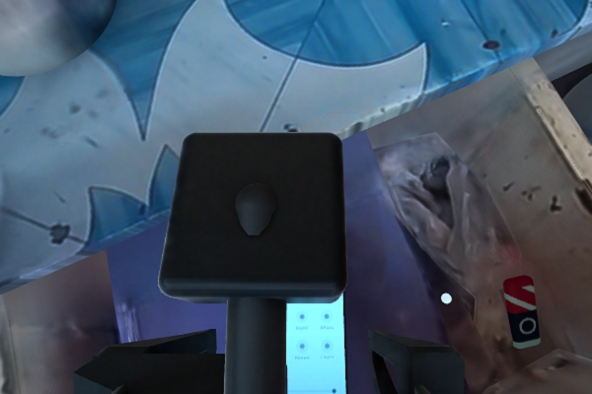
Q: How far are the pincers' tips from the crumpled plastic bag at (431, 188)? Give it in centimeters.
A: 14.9 cm.
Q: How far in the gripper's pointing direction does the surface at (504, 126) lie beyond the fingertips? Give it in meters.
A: 0.045 m.
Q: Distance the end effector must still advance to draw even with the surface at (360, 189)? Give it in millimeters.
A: 56 mm.
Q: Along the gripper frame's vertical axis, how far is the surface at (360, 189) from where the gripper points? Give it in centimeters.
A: Up: 8.6 cm.
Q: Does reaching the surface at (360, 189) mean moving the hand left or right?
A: Right.
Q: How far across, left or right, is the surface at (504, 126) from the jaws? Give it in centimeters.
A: Right: 14.6 cm.
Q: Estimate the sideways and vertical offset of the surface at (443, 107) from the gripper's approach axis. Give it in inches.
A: Right: 4.9 in; up: 6.1 in.
